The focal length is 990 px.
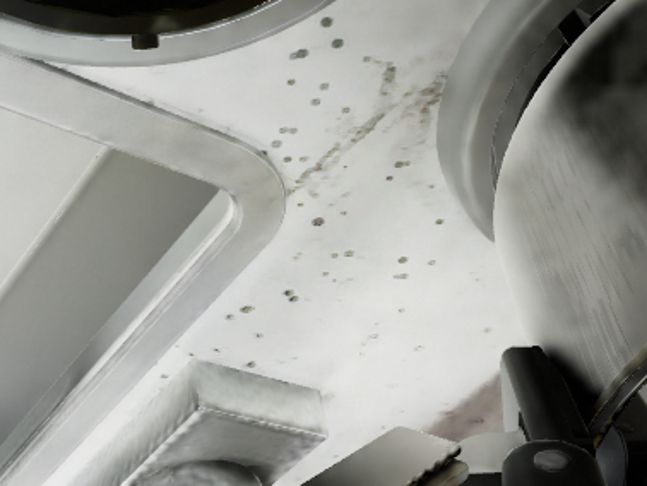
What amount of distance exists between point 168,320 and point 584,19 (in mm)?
143

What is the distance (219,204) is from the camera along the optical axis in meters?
0.266

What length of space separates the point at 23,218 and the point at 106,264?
4.9 cm

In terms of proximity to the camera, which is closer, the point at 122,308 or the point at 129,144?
the point at 129,144

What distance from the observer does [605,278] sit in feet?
0.459

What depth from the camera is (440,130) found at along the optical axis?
9.80 inches

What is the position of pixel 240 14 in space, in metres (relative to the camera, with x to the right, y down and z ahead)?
(-0.017, -0.047, 0.199)

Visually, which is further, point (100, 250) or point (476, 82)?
point (100, 250)

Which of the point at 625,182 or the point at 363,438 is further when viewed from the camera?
the point at 363,438

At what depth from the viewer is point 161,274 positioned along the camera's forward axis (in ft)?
0.924

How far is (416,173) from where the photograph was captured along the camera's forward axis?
0.860 feet

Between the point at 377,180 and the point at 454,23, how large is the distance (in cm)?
5.2

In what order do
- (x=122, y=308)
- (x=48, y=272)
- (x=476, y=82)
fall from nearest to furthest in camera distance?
(x=476, y=82) → (x=122, y=308) → (x=48, y=272)

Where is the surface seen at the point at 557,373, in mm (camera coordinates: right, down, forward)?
(36, 20, 153)

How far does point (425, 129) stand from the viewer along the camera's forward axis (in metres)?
0.250

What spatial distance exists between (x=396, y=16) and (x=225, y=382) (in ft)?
0.449

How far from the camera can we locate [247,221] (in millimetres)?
260

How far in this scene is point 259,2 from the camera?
189mm

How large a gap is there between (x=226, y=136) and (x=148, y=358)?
0.090m

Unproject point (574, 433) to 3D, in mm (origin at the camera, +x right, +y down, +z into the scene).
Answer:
(34, 26, 134)

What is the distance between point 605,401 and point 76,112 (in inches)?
5.41

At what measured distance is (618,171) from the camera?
14.1 cm

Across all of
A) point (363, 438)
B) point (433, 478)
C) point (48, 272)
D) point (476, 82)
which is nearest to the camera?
point (433, 478)
